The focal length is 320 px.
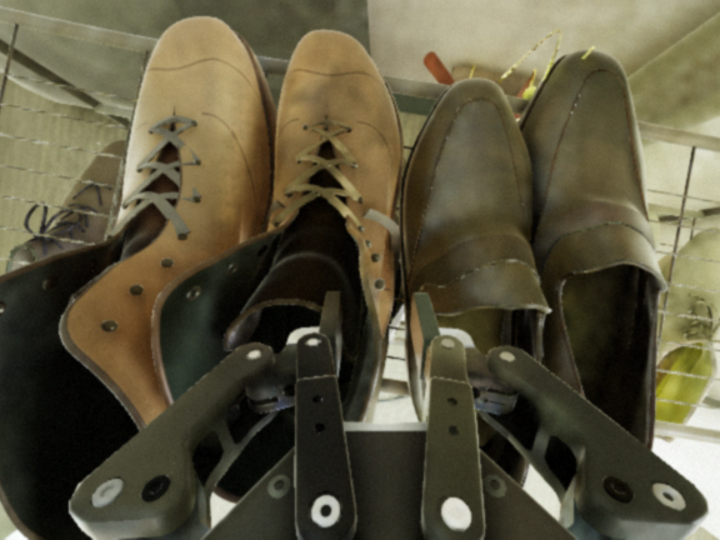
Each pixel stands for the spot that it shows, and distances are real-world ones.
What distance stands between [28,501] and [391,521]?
153 mm

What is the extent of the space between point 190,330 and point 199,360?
1.4 cm

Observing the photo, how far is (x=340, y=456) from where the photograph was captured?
0.07 meters

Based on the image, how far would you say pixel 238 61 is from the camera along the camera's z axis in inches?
9.30

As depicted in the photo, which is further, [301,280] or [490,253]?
[490,253]

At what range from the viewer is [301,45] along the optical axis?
240 millimetres

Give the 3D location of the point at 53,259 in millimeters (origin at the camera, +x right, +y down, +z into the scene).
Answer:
(-137, -5, 148)

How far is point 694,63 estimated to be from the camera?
0.42 metres

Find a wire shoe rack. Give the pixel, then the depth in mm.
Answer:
(690, 139), 296 mm

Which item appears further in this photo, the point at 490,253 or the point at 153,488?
the point at 490,253

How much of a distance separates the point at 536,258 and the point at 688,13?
515 millimetres

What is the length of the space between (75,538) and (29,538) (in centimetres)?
1.5

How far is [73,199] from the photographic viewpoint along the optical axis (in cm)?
43.8

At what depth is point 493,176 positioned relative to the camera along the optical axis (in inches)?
9.59

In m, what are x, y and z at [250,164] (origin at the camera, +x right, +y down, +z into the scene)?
(-0.078, -0.075, 0.233)

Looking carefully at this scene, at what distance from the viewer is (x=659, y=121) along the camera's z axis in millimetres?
494

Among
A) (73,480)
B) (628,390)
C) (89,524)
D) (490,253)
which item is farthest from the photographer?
(628,390)

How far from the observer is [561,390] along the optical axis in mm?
95
